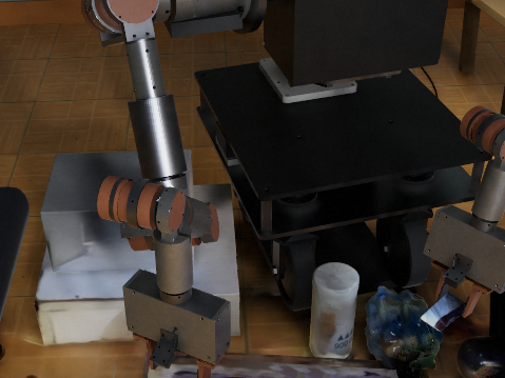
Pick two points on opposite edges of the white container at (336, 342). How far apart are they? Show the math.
Physical size ≈ 8.5 cm
Edges: (311, 322), (353, 325)
Size in the image = √((353 - 311)² + (325 - 322)²) = 42 px
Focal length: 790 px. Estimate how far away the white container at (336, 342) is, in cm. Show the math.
Depth = focal length × physical size / size in the image = 790 × 8.5 / 42 = 159.9 cm
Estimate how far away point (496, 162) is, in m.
1.195
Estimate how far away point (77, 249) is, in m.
1.639
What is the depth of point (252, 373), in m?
1.546
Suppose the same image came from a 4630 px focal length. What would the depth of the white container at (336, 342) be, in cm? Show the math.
Depth = focal length × physical size / size in the image = 4630 × 8.5 / 42 = 937.0 cm
